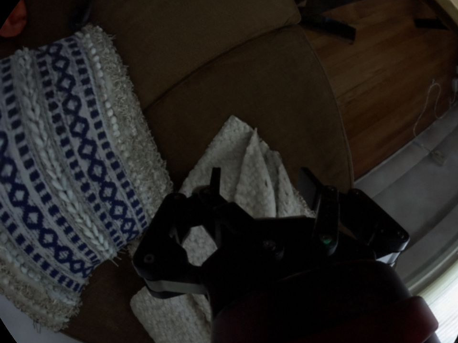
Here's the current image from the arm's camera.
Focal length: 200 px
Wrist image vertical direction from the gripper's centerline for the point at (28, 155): up
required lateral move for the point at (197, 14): left
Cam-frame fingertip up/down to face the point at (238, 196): down
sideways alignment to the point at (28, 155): left 32.6 centimetres
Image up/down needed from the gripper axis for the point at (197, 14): up
